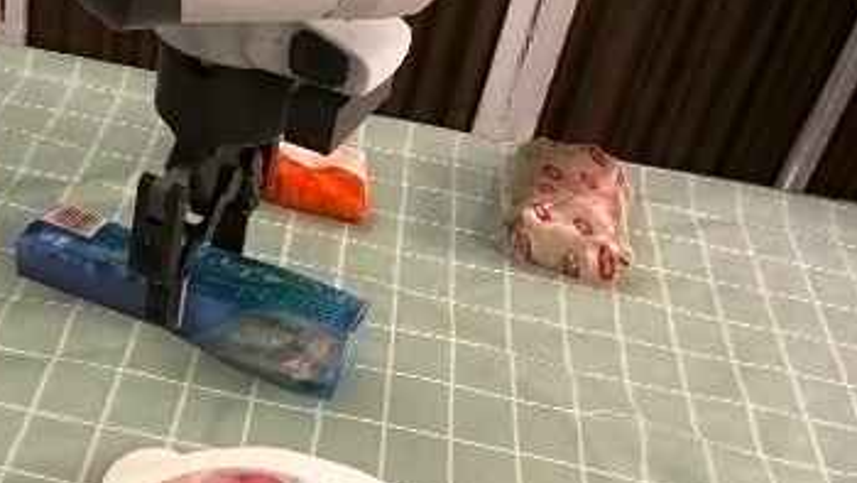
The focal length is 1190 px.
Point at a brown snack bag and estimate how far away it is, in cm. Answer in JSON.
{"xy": [579, 236], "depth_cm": 82.2}
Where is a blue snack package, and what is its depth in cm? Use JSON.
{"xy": [248, 302], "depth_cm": 67.8}
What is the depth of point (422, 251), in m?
0.84
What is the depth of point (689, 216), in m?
0.94
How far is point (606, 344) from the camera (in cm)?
78.9
